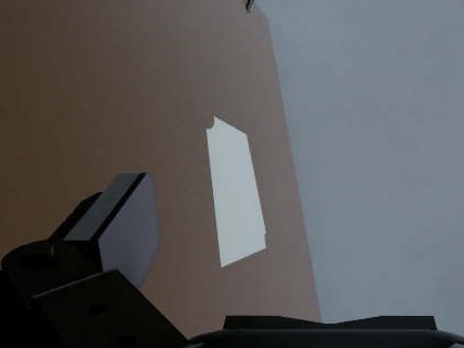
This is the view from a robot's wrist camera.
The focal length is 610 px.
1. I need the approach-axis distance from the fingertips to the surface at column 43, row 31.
~9.1 centimeters.
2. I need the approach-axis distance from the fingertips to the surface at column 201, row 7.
~33.3 centimeters.
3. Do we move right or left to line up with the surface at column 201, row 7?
Left.
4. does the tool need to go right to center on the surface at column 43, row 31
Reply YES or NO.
NO.
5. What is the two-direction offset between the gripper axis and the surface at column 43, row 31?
Left: 10.9 centimeters, up: 2.6 centimeters.
